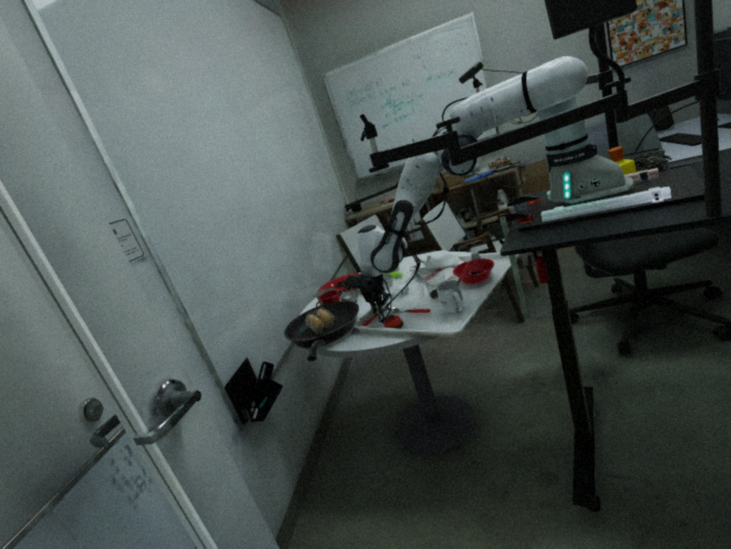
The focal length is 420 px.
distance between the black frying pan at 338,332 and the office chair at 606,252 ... 5 ft
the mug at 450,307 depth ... 5 ft
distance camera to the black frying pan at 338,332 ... 5 ft
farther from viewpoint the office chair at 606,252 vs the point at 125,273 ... the office chair at 606,252
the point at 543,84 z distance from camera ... 4 ft
